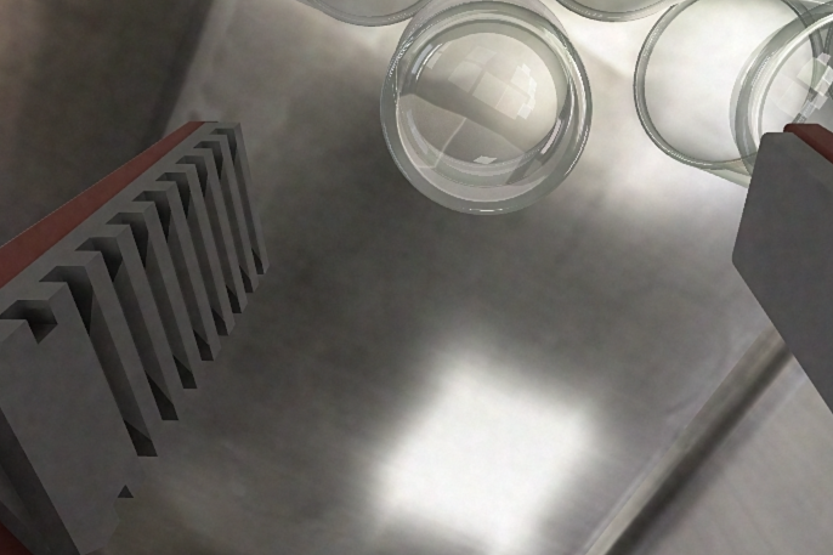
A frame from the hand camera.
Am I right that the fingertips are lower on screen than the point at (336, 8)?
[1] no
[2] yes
[2] yes
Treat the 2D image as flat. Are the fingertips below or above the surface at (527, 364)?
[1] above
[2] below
[1] above
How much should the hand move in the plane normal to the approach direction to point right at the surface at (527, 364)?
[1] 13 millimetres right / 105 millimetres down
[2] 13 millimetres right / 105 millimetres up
[1] 13 millimetres right / 105 millimetres down
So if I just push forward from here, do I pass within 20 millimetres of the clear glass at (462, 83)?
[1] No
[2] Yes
[2] Yes
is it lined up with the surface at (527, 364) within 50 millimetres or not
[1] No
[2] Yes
[1] No
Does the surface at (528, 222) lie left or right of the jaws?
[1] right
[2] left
[1] right
